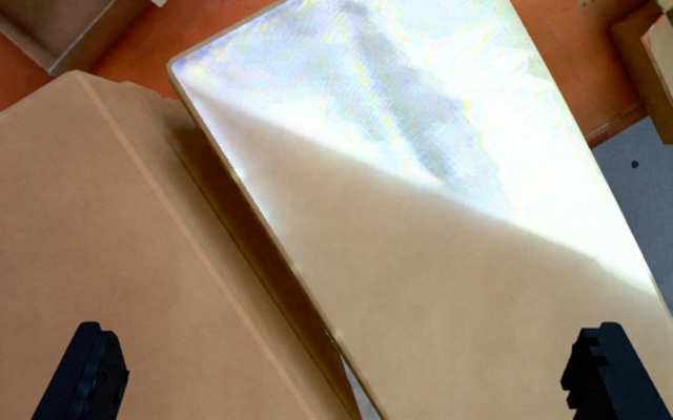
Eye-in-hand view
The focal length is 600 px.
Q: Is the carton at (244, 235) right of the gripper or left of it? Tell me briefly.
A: I'm going with left.
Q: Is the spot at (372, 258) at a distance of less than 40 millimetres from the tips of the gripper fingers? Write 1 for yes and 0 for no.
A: 0
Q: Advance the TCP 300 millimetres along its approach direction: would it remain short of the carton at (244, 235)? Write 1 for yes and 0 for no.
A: 0
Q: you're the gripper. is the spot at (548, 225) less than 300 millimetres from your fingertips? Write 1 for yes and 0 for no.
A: 1
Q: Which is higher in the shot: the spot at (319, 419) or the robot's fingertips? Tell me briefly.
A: In the shot, the robot's fingertips appear higher than the spot at (319, 419).
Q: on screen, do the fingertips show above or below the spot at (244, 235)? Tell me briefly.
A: The fingertips appear below the spot at (244, 235) in the photo.
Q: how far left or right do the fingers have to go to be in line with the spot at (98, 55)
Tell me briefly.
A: Just about 177 millimetres left.
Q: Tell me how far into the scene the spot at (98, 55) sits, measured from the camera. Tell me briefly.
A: I'd say 438 millimetres.
